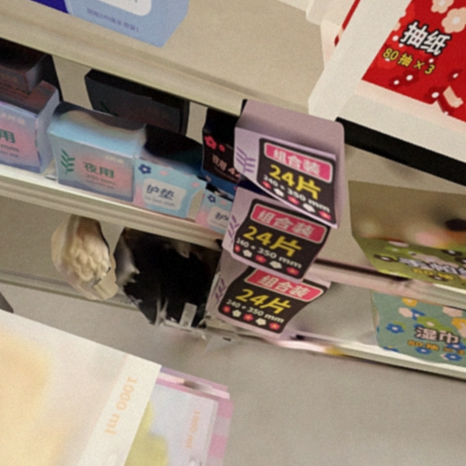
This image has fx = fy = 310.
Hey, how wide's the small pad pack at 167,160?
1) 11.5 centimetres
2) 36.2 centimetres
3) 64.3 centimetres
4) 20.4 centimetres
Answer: 1
